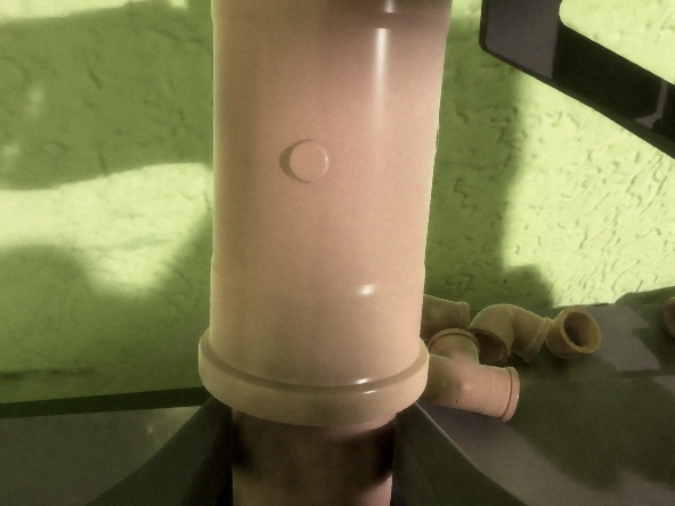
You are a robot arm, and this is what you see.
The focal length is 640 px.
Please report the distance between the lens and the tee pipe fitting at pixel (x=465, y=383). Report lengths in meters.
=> Looks like 0.401 m.
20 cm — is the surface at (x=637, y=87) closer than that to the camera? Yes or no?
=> Yes
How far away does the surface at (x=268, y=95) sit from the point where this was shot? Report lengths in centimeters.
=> Roughly 7.5 cm from the viewpoint.
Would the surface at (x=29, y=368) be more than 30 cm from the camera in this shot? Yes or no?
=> Yes
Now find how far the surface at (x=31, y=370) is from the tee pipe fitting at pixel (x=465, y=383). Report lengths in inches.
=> Somewhere around 11.8 in.
